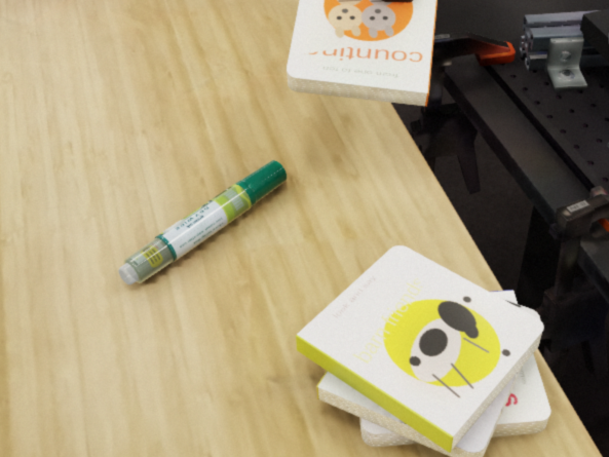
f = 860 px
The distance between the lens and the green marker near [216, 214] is 0.56 metres.
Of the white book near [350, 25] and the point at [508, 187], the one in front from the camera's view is the white book near [350, 25].
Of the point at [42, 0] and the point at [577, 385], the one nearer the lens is the point at [42, 0].
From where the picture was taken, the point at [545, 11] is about 1.04 metres away.
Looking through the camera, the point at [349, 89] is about 0.53 metres away.
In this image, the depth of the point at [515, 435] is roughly 0.46 metres.
